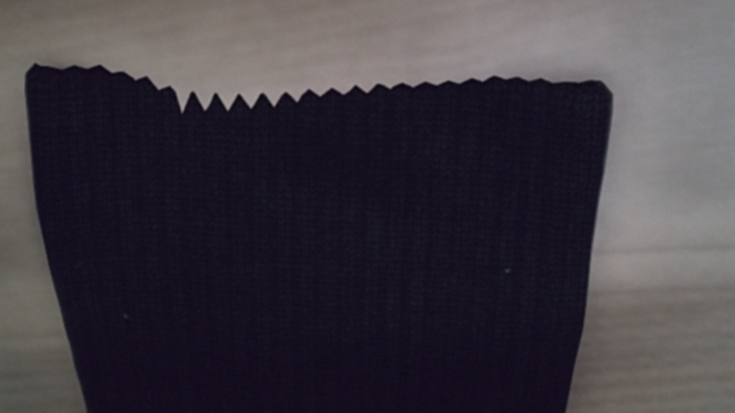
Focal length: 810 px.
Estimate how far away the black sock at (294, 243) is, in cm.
10.8
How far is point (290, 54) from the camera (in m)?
0.102
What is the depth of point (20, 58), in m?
0.102
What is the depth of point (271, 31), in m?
0.100
